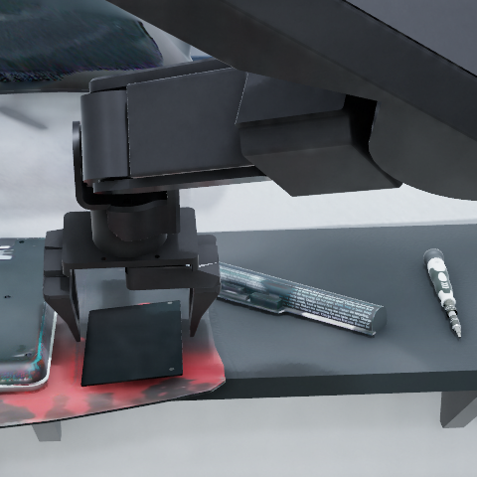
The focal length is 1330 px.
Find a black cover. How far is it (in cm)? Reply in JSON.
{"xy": [120, 343], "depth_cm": 107.3}
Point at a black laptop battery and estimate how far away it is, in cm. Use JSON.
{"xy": [262, 288], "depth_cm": 114.8}
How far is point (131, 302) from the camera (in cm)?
115.7
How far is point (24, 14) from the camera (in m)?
1.131
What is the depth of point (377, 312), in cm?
109.4
